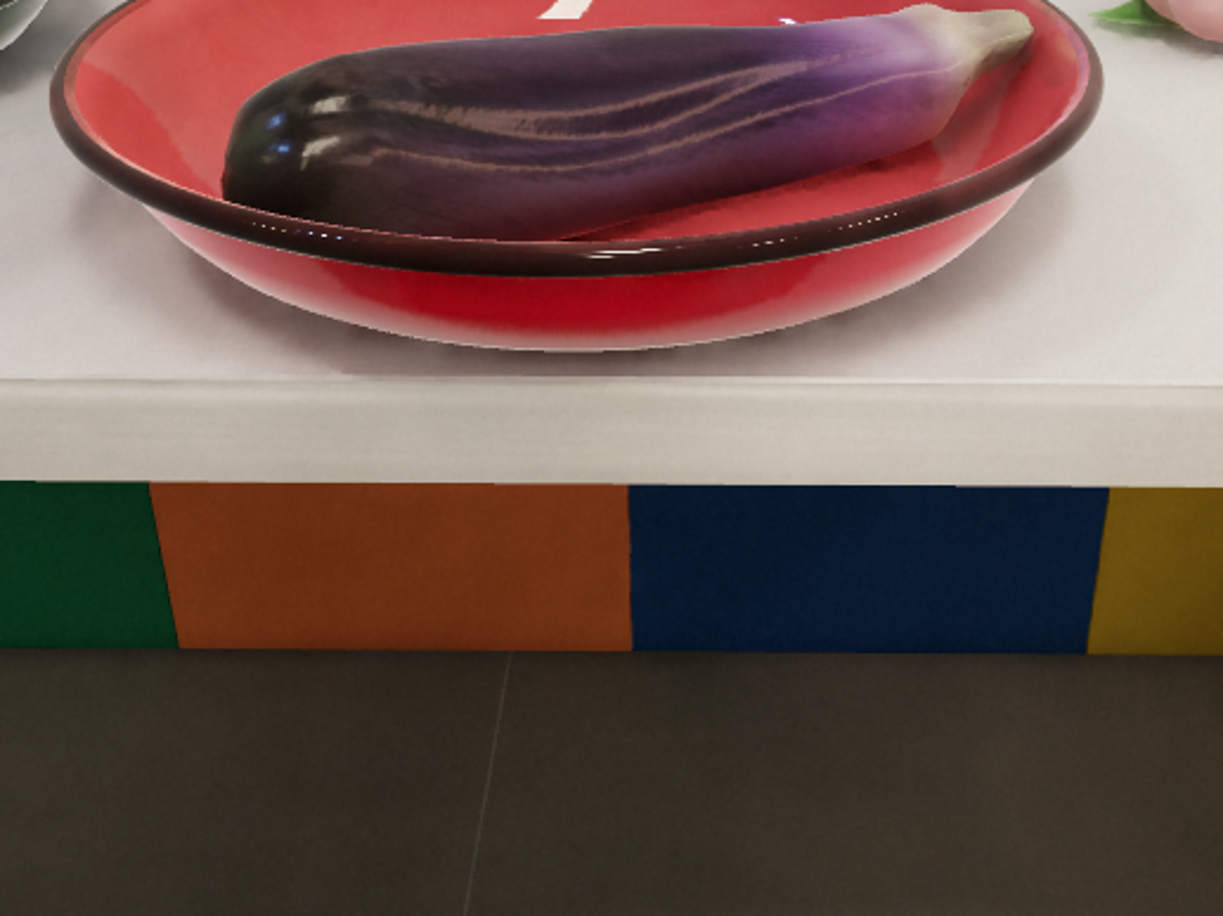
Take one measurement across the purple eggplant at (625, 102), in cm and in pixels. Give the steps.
True size ≈ 4.5 cm
Opposite edges: (620, 26), (635, 219)
Apparent size = sqrt((635 - 620)^2 + (219 - 26)^2) = 194 px
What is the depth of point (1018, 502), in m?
1.049
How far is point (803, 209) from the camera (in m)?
0.392
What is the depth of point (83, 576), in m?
1.079
